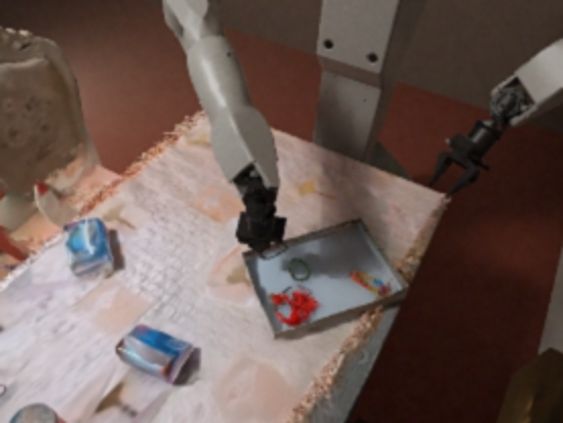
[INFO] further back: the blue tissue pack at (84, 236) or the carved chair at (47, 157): the carved chair
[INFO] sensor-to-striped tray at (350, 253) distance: 1.11 m
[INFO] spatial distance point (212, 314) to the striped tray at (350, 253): 0.38 m
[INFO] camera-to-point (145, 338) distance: 0.87 m
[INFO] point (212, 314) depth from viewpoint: 0.98 m
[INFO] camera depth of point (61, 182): 1.56 m
